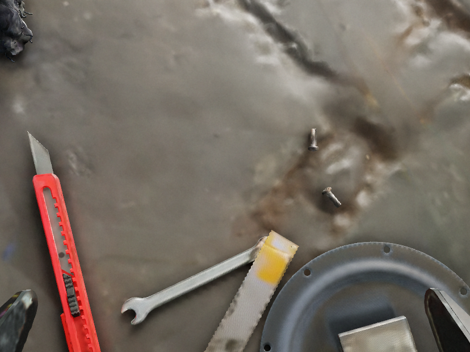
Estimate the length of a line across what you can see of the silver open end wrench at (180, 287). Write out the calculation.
True span: about 8.1 cm
Endpoints: (134, 311), (261, 247)
Apparent span = sqrt((261 - 134)^2 + (311 - 247)^2) = 142 px
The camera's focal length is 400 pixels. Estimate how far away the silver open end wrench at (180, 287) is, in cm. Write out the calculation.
Depth = focal length * true span / apparent span = 400 * 8.1 / 142 = 22.8 cm
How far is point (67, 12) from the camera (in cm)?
23.3
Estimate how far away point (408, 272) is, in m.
0.236
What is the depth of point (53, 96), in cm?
22.9
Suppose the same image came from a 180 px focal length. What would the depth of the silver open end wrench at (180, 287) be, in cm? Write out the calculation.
Depth = focal length * true span / apparent span = 180 * 8.1 / 142 = 10.3 cm
